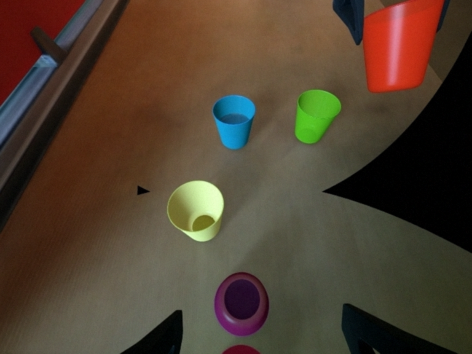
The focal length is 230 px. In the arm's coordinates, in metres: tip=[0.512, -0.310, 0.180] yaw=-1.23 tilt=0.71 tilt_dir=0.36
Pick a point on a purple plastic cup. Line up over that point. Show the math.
Purple plastic cup: pixel (235, 308)
Going straight down, the gripper lands at: (250, 318)
Error right in the picture ≈ -0.016 m
Error up in the picture ≈ 0.009 m
Picture right, in the arm's axes = (cos(yaw), sin(yaw)) = (cos(-1.23), sin(-1.23)) = (0.334, -0.942)
Picture up, in the arm's axes = (-sin(yaw), cos(yaw)) = (0.942, 0.334)
Move = error right * picture right + error up * picture up = -0.016 * (0.334, -0.942) + 0.009 * (0.942, 0.334) = (0.003, 0.018) m
New position = tip + move = (0.512, -0.310) + (0.003, 0.018) = (0.515, -0.292) m
Length of the move = sqrt(0.003^2 + 0.018^2) = 0.018 m
Lined up before the move (within 0.02 m)? 0.018 < 0.02, so yes
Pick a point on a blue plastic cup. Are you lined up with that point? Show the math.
Blue plastic cup: pixel (243, 112)
Going straight down, the gripper lands at: (250, 318)
Error right in the picture ≈ -0.002 m
Error up in the picture ≈ 0.347 m
Picture right, in the arm's axes = (cos(yaw), sin(yaw)) = (cos(-1.23), sin(-1.23)) = (0.334, -0.942)
Picture up, in the arm's axes = (-sin(yaw), cos(yaw)) = (0.942, 0.334)
Move = error right * picture right + error up * picture up = -0.002 * (0.334, -0.942) + 0.347 * (0.942, 0.334) = (0.326, 0.118) m
New position = tip + move = (0.512, -0.310) + (0.326, 0.118) = (0.838, -0.192) m
Length of the move = sqrt(0.326^2 + 0.118^2) = 0.347 m
Lined up (within 0.02 m)? 0.347 >= 0.02, so no
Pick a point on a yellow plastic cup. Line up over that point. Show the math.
Yellow plastic cup: pixel (206, 210)
Going straight down, the gripper lands at: (250, 318)
Error right in the picture ≈ -0.068 m
Error up in the picture ≈ 0.157 m
Picture right, in the arm's axes = (cos(yaw), sin(yaw)) = (cos(-1.23), sin(-1.23)) = (0.334, -0.942)
Picture up, in the arm's axes = (-sin(yaw), cos(yaw)) = (0.942, 0.334)
Move = error right * picture right + error up * picture up = -0.068 * (0.334, -0.942) + 0.157 * (0.942, 0.334) = (0.125, 0.116) m
New position = tip + move = (0.512, -0.310) + (0.125, 0.116) = (0.637, -0.194) m
Length of the move = sqrt(0.125^2 + 0.116^2) = 0.171 m
Lined up before the move (within 0.02 m)? 0.171 >= 0.02, so no
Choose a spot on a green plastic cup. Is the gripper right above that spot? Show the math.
Green plastic cup: pixel (311, 102)
Going straight down, the gripper lands at: (250, 318)
Error right in the picture ≈ 0.136 m
Error up in the picture ≈ 0.365 m
Picture right, in the arm's axes = (cos(yaw), sin(yaw)) = (cos(-1.23), sin(-1.23)) = (0.334, -0.942)
Picture up, in the arm's axes = (-sin(yaw), cos(yaw)) = (0.942, 0.334)
Move = error right * picture right + error up * picture up = 0.136 * (0.334, -0.942) + 0.365 * (0.942, 0.334) = (0.389, -0.006) m
New position = tip + move = (0.512, -0.310) + (0.389, -0.006) = (0.901, -0.316) m
Length of the move = sqrt(0.389^2 + (-0.006)^2) = 0.389 m
Lined up (within 0.02 m)? 0.389 >= 0.02, so no
